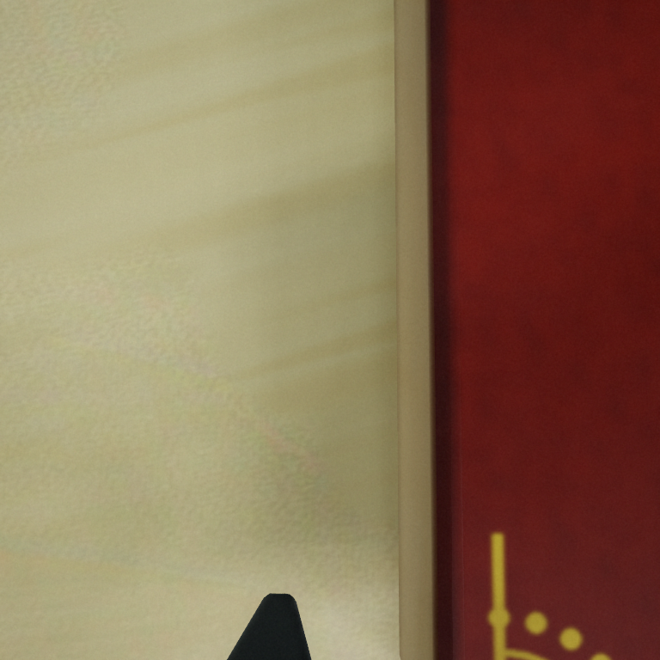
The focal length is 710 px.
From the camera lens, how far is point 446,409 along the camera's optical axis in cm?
10.6

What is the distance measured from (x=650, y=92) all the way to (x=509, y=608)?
0.081m

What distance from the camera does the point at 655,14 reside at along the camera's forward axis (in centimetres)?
11.1

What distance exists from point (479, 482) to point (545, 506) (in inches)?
0.41

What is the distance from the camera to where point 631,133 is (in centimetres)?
11.0

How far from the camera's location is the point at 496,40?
11.1 cm

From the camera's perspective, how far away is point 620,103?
110 millimetres

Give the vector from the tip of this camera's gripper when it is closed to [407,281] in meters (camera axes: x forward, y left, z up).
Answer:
(0.019, -0.023, 0.058)

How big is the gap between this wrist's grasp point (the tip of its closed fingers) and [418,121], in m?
0.088

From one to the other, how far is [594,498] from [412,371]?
0.128 feet

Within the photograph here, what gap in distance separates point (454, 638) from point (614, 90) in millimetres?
86

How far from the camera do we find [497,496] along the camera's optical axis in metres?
0.105

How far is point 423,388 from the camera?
11.5 centimetres

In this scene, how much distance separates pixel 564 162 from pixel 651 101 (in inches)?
0.67

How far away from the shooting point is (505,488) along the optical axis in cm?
10.5

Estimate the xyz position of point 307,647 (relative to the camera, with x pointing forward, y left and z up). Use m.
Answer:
(0.099, 0.003, -0.044)

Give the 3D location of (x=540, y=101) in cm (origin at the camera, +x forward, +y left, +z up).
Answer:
(11.0, -3.3, 3.5)

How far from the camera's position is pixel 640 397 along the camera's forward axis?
4.18 inches

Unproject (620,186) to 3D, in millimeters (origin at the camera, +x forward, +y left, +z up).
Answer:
(109, -45, 22)
